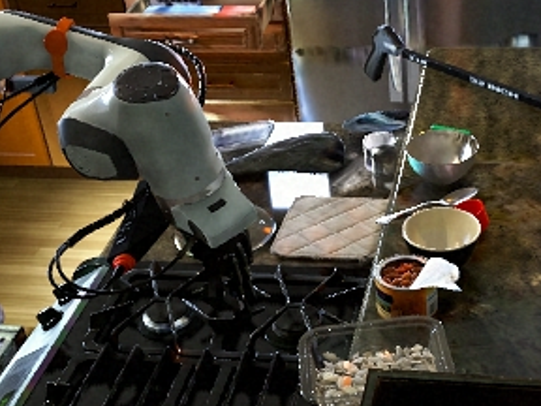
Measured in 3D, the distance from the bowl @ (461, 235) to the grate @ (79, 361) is 2 feet.
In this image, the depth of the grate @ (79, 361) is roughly 5 feet.
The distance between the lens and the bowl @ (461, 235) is 5 feet.
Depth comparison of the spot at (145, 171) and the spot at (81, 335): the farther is the spot at (81, 335).
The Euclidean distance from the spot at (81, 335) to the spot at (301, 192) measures 2 feet.
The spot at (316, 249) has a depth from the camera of 6 feet.
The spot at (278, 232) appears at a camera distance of 6 feet.
